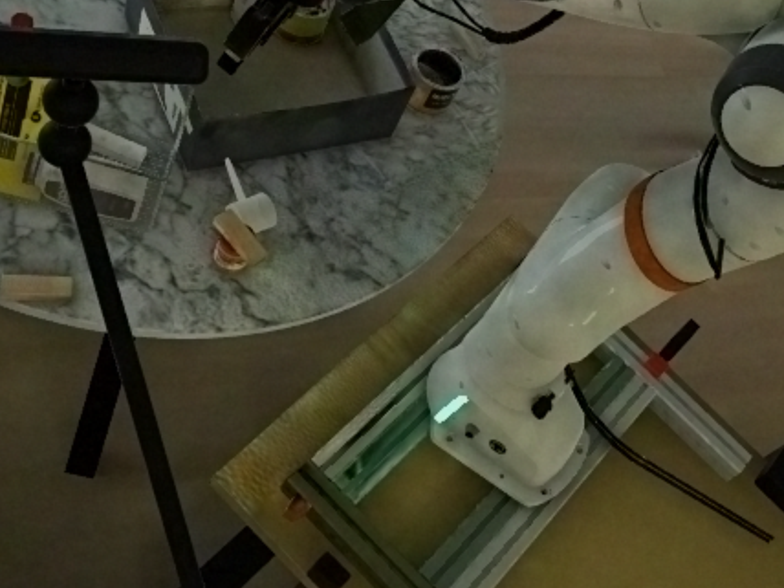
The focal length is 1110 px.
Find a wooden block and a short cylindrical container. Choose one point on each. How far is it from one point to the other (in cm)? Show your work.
Wooden block: pixel (233, 229), depth: about 134.1 cm
Short cylindrical container: pixel (442, 65), depth: about 167.8 cm
Gap across the image: about 34.8 cm
Depth gap = 167.8 - 134.1 = 33.7 cm
Total distance = sqrt(gap across the image^2 + depth gap^2) = sqrt(34.8^2 + 33.7^2) = 48.4 cm
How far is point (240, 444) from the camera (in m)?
2.063
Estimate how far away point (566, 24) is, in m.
3.038
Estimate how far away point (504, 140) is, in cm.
272.1
